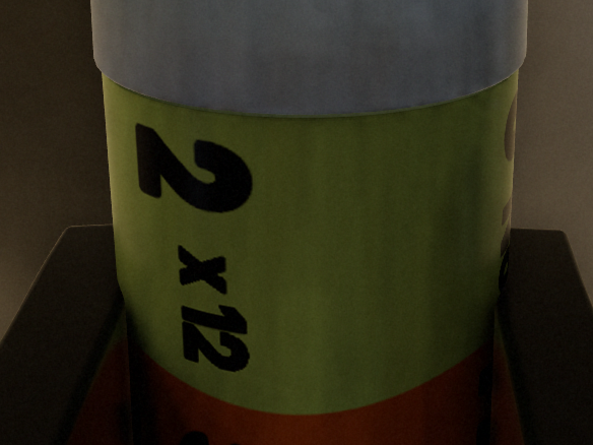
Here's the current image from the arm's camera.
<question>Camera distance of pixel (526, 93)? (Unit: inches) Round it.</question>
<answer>5</answer>
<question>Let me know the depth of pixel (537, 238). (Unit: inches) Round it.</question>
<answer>4</answer>
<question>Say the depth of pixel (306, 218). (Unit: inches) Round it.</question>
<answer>3</answer>
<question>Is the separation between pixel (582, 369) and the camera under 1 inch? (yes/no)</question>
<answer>No.</answer>
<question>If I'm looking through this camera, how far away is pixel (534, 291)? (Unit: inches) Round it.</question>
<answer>3</answer>
